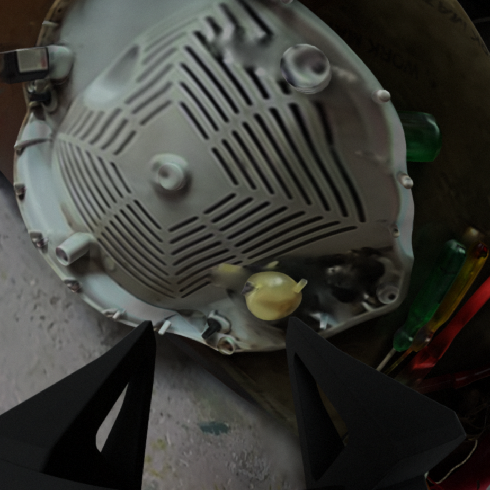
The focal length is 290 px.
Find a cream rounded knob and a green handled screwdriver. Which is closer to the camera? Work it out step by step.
Cream rounded knob: pixel (274, 296), depth ≈ 18.6 cm
Green handled screwdriver: pixel (451, 250), depth ≈ 15.7 cm
Depths: 15.7 < 18.6
Answer: green handled screwdriver
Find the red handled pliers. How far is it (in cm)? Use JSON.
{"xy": [429, 358], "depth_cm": 21.0}
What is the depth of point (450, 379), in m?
0.216
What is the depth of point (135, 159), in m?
0.152
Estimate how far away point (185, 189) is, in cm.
15.4
